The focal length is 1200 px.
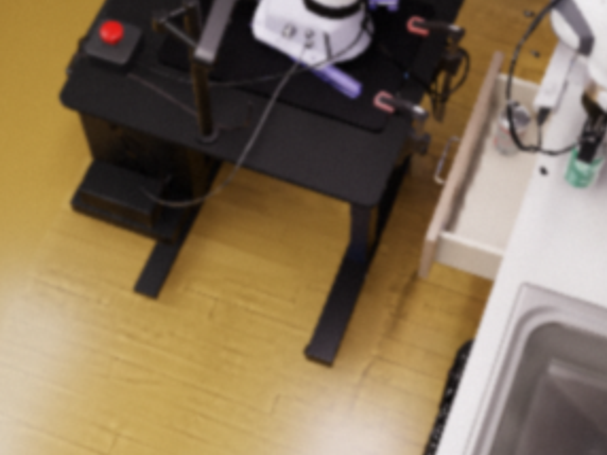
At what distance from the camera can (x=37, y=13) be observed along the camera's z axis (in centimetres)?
341.7

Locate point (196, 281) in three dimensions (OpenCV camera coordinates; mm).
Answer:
(-270, 136, 3021)

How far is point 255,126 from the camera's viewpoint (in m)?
2.24

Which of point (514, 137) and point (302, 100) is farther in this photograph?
point (302, 100)

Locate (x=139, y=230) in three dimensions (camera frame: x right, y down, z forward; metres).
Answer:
(-0.410, 0.008, 2.987)

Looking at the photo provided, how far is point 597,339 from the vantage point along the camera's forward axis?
202.0cm

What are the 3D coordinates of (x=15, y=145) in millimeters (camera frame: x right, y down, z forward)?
(-772, -219, 3212)

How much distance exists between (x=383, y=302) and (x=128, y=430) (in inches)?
27.50

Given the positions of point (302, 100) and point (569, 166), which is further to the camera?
point (302, 100)

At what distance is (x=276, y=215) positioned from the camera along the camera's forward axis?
3.11 m

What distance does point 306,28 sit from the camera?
221.1 centimetres

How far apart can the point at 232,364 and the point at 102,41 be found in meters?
0.96

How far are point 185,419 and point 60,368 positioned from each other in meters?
0.34

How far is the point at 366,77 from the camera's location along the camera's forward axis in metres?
2.27

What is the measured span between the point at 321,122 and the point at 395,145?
0.14 meters

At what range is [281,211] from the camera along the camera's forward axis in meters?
3.12

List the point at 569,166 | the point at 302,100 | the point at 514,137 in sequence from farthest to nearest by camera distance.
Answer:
the point at 302,100 > the point at 569,166 > the point at 514,137

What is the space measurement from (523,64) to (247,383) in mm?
1177

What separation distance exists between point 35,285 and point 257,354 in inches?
23.48

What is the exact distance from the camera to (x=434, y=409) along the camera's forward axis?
2.86 metres

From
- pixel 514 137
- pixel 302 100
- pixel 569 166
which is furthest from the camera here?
pixel 302 100

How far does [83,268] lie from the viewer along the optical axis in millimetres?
3039
